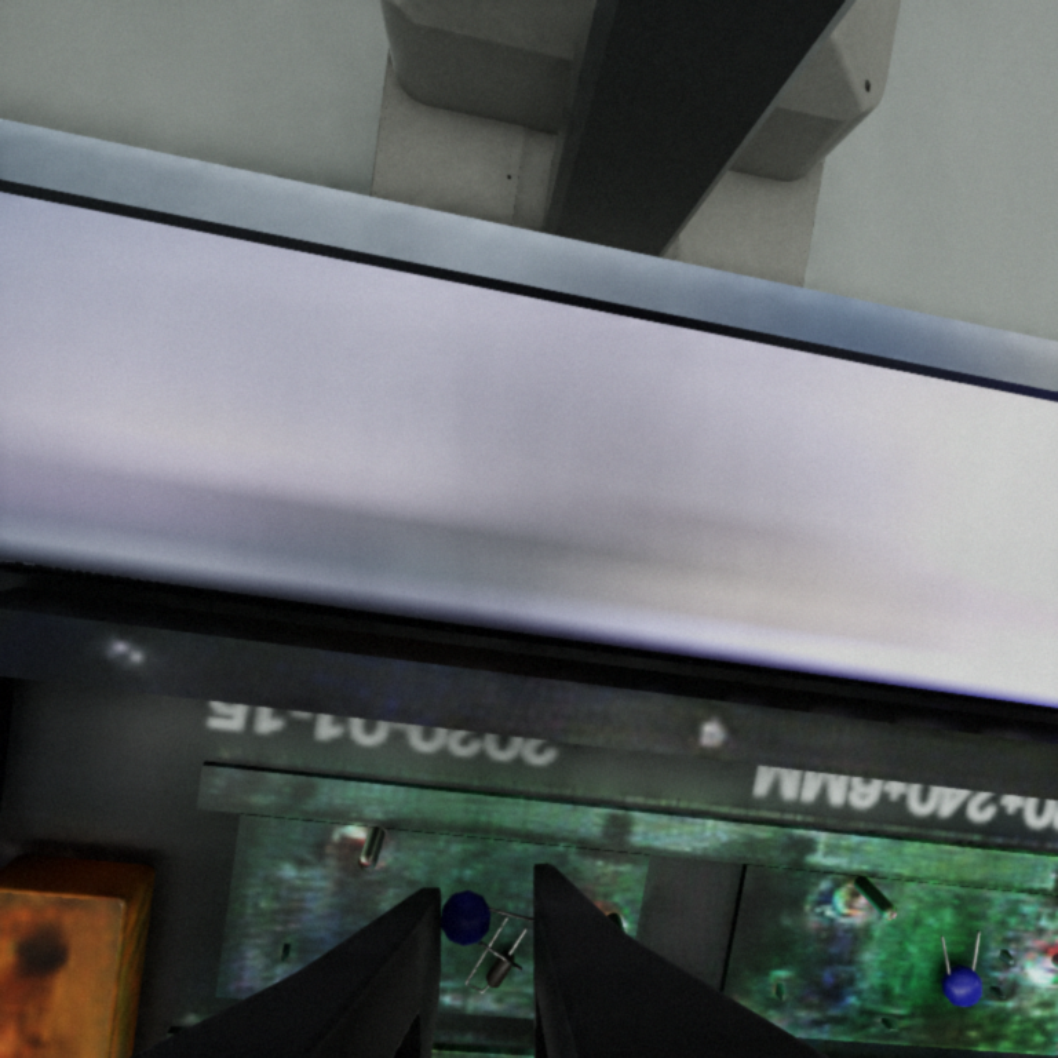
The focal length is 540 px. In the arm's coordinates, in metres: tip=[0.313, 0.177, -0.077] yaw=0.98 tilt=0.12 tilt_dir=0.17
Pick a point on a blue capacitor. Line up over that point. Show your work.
Blue capacitor: pixel (967, 985)
Going straight down, the gripper lands at: (487, 866)
Error right in the picture ≈ 0.083 m
Error up in the picture ≈ -0.024 m
Picture right, in the arm's axes = (cos(yaw), sin(yaw)) = (cos(0.98), sin(0.98)) = (0.557, 0.830)
Picture up, in the arm's axes = (-sin(yaw), cos(yaw)) = (-0.830, 0.557)
Move = error right * picture right + error up * picture up = 0.083 * (0.557, 0.830) + (-0.024) * (-0.830, 0.557) = (0.066, 0.056) m
Goal = tip + move = (0.313, 0.177) + (0.066, 0.056) = (0.379, 0.233) m
Length of the move = sqrt(0.066^2 + 0.056^2) = 0.087 m
Lined up to begin with (within 0.02 m)? 0.087 >= 0.02, so no
